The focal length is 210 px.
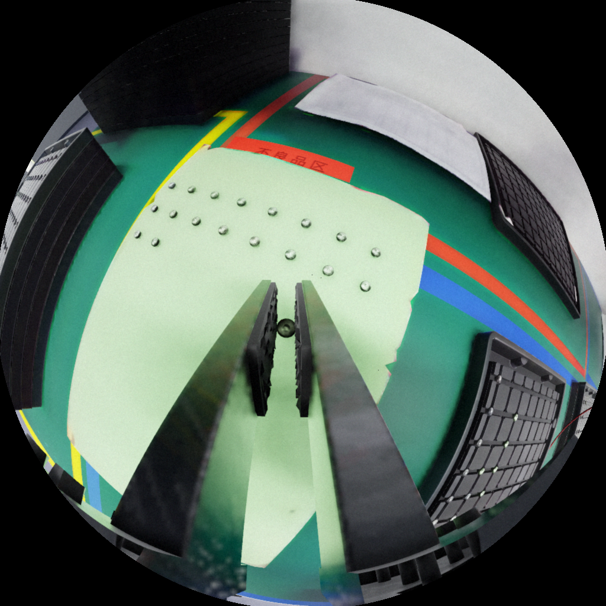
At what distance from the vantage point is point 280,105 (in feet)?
0.723

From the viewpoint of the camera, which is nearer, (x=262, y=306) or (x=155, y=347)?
(x=262, y=306)

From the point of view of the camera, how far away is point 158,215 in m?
0.166

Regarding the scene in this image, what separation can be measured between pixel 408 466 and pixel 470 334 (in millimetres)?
135

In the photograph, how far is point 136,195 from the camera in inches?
6.91

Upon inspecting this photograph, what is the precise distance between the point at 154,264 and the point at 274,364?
0.137 metres

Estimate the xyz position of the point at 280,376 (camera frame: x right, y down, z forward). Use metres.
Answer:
(-0.016, 0.051, 0.142)

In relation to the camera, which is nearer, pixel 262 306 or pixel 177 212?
pixel 262 306

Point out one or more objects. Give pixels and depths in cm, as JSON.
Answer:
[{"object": "white sheets", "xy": [383, 110], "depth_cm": 19.9}, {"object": "tray", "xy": [95, 189], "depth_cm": 14.5}]

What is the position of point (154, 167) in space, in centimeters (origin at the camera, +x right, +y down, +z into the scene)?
(-19.2, -17.6, 18.6)

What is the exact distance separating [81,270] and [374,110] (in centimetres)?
43.6

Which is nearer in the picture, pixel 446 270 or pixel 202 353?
pixel 202 353

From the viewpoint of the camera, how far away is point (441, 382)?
0.148m

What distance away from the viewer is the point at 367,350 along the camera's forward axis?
0.149 m

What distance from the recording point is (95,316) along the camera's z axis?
0.141m

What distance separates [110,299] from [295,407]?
0.197m

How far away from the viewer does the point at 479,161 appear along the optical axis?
0.196m

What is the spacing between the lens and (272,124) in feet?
0.677
